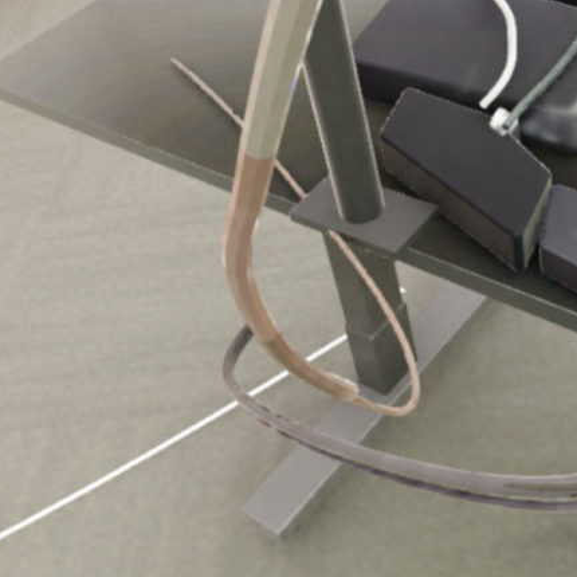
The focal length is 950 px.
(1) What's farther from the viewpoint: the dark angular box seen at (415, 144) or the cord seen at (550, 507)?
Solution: The dark angular box.
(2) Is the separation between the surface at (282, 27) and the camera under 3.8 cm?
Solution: Nope.
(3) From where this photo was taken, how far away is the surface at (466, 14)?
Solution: ~72.0 cm.
